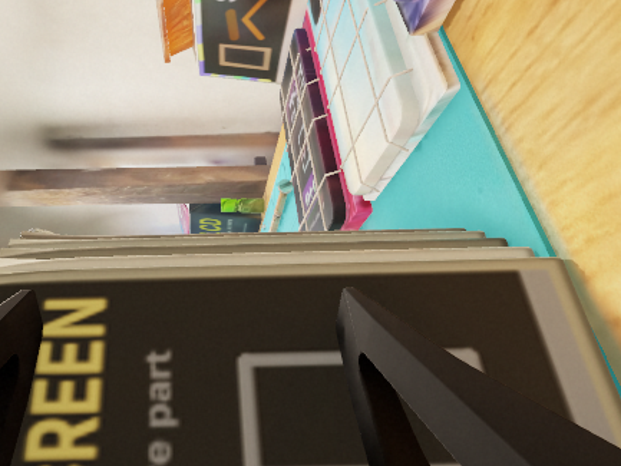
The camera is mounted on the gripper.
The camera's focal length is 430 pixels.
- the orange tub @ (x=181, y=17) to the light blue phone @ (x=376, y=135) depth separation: 4.9 inches
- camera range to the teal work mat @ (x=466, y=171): 7.0 inches
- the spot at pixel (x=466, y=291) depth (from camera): 5.2 inches
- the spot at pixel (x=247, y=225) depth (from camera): 25.1 inches
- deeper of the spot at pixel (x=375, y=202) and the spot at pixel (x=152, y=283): the spot at pixel (x=375, y=202)
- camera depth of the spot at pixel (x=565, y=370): 5.2 inches
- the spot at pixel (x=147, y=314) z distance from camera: 4.2 inches
